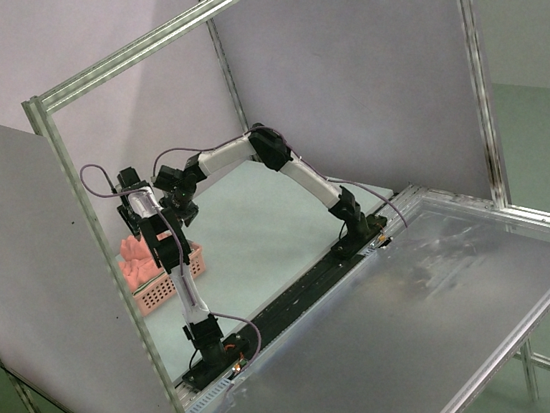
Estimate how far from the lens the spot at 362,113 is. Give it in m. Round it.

2.8

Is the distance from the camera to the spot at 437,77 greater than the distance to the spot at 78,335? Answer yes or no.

Yes

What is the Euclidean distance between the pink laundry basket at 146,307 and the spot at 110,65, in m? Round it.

1.2

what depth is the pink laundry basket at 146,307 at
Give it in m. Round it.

2.6

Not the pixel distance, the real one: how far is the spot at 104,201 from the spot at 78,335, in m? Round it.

1.0

